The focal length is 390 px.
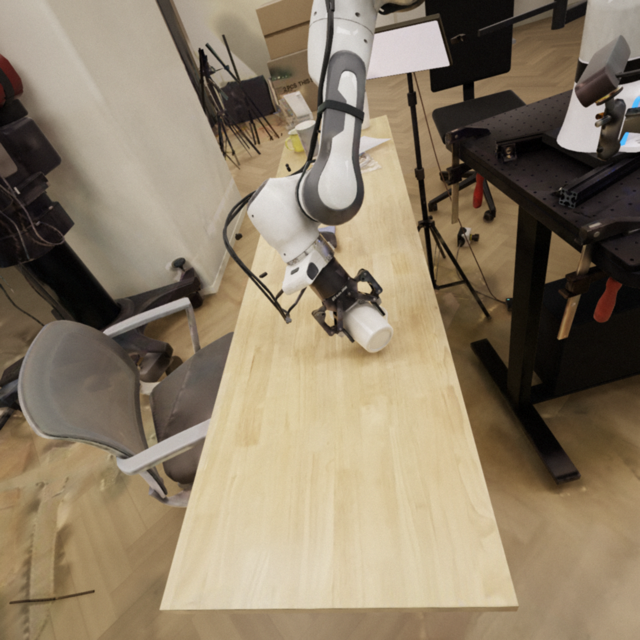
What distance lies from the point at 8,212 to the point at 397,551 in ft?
5.787

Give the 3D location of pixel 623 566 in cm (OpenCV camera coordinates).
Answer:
(78.1, 63.4, 100.4)

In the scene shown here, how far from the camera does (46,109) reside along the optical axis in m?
1.723

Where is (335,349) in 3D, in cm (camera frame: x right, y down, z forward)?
(3.4, 6.6, 87.8)

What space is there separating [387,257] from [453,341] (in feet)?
2.470

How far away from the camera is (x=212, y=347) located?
133.8 centimetres

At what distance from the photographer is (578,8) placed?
84.2cm

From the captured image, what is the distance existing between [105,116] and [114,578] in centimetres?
185.0

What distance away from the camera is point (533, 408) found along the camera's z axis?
4.223ft

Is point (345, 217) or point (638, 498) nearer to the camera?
point (345, 217)

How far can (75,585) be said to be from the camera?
4.436ft

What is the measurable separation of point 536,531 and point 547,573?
4.09 inches

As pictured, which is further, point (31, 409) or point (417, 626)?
point (417, 626)

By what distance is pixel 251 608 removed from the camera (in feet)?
1.845

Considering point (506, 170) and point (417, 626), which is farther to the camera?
point (417, 626)

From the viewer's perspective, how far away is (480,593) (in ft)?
1.660

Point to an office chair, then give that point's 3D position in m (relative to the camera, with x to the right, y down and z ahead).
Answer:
(98, 397), at (-0.570, 0.200, 1.004)

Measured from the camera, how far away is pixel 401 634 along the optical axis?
102.6 cm
